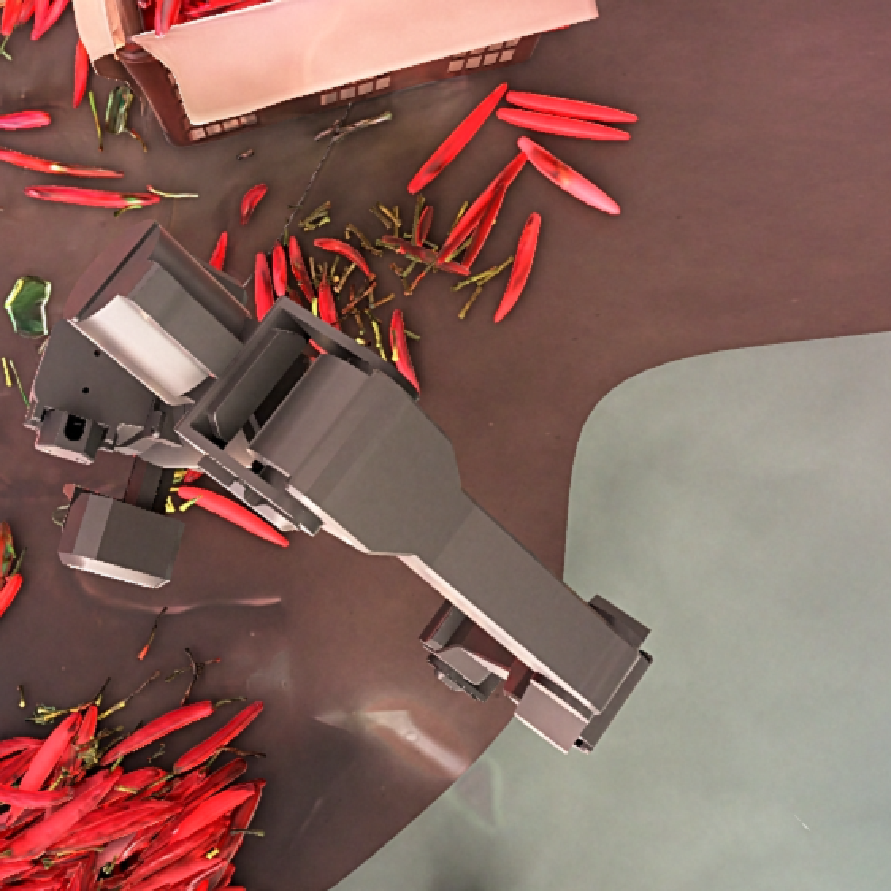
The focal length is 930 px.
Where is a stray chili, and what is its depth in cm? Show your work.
Location: (430, 167)
Endpoints: (409, 193), (507, 85)
Apparent size = sqrt((507 - 409)^2 + (193 - 85)^2) = 146 px
Actual size ≈ 17.1 cm
Depth = focal length * actual size / apparent size = 930 * 17.1 / 146 = 108.9 cm
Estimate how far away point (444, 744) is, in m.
0.916
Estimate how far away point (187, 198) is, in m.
1.026
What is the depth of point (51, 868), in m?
0.857
